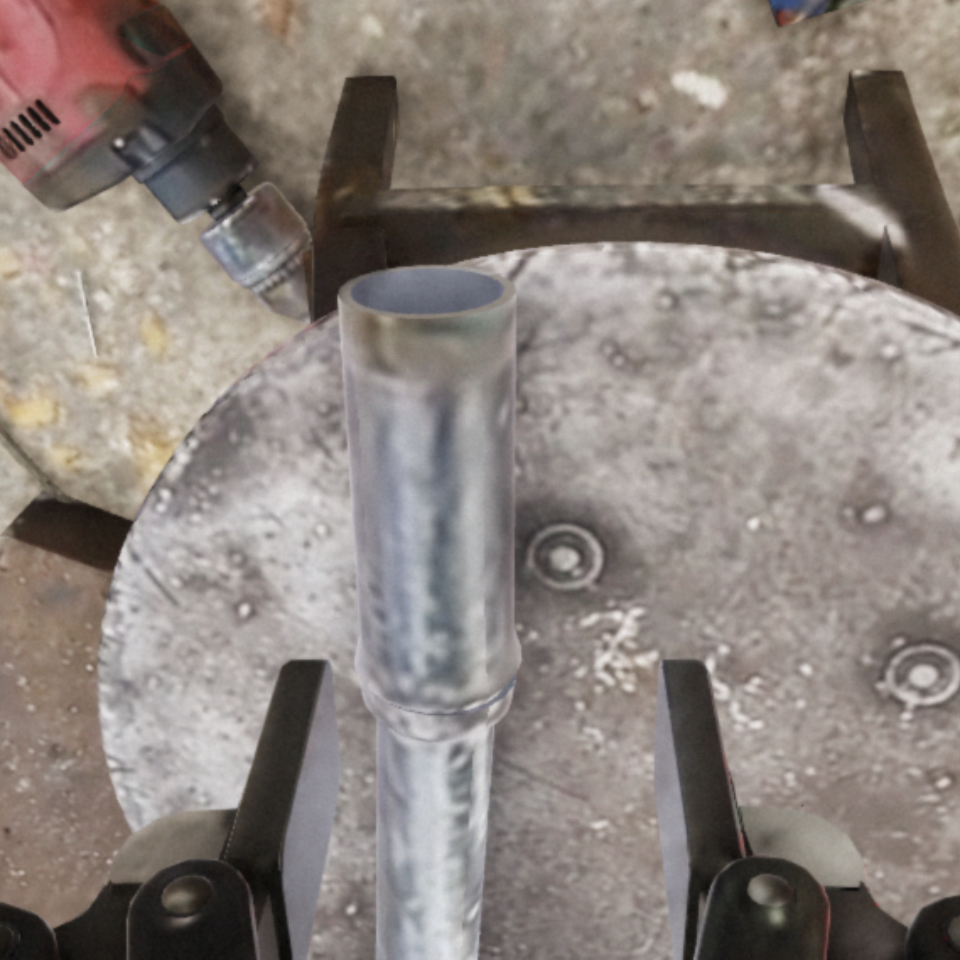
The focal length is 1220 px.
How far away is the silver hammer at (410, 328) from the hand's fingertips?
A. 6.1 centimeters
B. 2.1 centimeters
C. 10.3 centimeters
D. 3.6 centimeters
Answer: A. 6.1 centimeters
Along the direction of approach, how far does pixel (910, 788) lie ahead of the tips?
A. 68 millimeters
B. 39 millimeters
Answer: A. 68 millimeters
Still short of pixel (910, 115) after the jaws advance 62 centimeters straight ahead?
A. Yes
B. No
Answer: B. No
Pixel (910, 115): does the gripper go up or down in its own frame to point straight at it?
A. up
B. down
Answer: A. up
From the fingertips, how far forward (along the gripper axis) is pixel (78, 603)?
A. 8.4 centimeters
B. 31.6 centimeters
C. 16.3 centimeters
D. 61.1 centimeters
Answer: B. 31.6 centimeters
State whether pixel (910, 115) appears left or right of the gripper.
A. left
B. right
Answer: B. right
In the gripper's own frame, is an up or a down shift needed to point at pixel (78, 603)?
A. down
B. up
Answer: A. down
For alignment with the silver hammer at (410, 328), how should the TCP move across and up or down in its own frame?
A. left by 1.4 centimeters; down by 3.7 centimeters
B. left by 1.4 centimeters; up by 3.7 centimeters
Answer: B. left by 1.4 centimeters; up by 3.7 centimeters
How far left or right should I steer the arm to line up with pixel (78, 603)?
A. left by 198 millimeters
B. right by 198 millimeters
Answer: A. left by 198 millimeters
